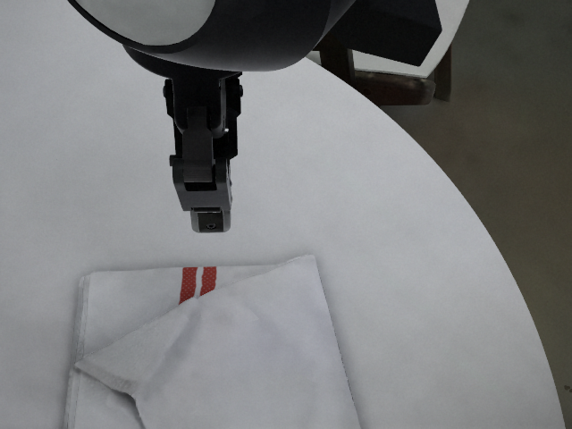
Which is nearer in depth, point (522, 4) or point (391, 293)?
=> Point (391, 293)
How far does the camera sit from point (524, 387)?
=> 60.2 cm
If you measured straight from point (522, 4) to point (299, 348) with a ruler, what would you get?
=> 162.6 cm
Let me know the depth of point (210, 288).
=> 63.4 cm
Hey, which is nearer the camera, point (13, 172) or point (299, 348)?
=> Point (299, 348)
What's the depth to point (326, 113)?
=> 75.7 cm
